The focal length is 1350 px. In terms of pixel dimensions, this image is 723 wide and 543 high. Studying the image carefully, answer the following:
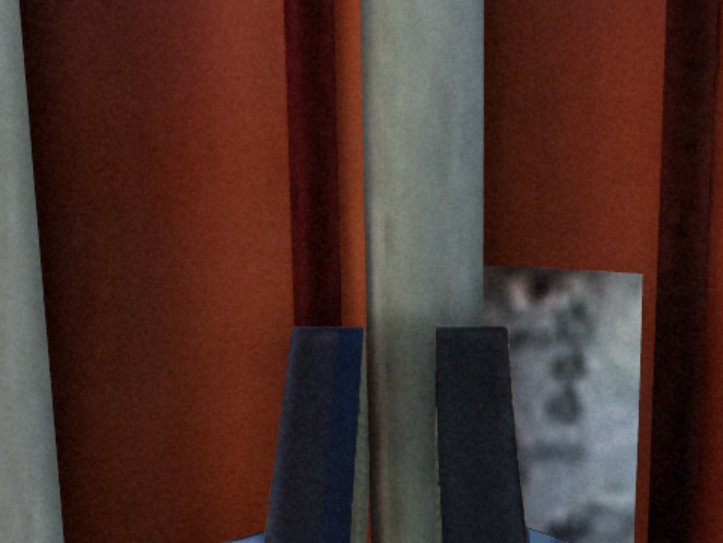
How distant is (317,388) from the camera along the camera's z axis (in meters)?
0.122

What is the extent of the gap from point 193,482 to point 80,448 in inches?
0.51

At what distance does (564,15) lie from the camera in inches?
6.08

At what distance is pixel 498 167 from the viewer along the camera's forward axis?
0.518ft

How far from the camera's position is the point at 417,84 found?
0.434ft

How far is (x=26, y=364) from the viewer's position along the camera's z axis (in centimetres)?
12.8

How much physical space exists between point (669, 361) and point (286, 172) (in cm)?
5.5

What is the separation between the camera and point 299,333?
0.419 feet

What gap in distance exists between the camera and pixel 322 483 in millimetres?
113

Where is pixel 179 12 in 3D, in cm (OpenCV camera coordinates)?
(-1.9, -2.7, 14.2)

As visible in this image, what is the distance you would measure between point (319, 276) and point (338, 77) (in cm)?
2.2

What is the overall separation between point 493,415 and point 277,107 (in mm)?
44

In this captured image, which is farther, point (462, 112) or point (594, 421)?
point (594, 421)

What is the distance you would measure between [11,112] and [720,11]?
82 mm

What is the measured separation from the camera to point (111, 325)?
0.148 m

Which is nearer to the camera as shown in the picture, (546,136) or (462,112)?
(462,112)

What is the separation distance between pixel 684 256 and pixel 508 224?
22mm

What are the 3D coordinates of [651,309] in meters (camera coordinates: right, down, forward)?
(0.035, 0.005, 0.162)

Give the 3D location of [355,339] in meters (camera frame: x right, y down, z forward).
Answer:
(-0.001, 0.006, 0.127)

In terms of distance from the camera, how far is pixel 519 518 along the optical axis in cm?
10.9
